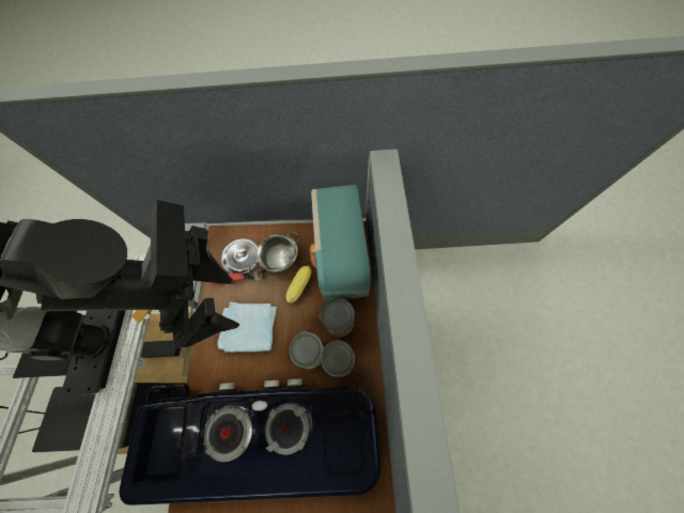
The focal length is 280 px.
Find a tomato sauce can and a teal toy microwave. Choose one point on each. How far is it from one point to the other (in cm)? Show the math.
Tomato sauce can: pixel (340, 316), depth ≈ 53.6 cm
Teal toy microwave: pixel (346, 231), depth ≈ 52.5 cm
Offset in the image plane ≈ 16.3 cm
Depth offset = 53.6 - 52.5 = 1.1 cm
Distance = √(offset in the image plane² + depth offset²) = √(16.3² + 1.1²) = 16.3 cm
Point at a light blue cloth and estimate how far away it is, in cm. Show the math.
Pixel: (231, 340)
Opposite edges: (245, 351), (248, 303)
Apparent size = √((248 - 245)² + (351 - 303)²) = 48 px
Actual size ≈ 10.0 cm
Depth = focal length × actual size / apparent size = 280 × 10.0 / 48 = 58.3 cm
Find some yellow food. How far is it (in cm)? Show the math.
Pixel: (306, 273)
Opposite edges: (289, 302), (307, 266)
Apparent size = √((307 - 289)² + (302 - 266)²) = 40 px
Actual size ≈ 8.9 cm
Depth = focal length × actual size / apparent size = 280 × 8.9 / 40 = 62.3 cm
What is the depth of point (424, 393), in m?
0.355
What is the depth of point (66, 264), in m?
0.218
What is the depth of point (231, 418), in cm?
50.0
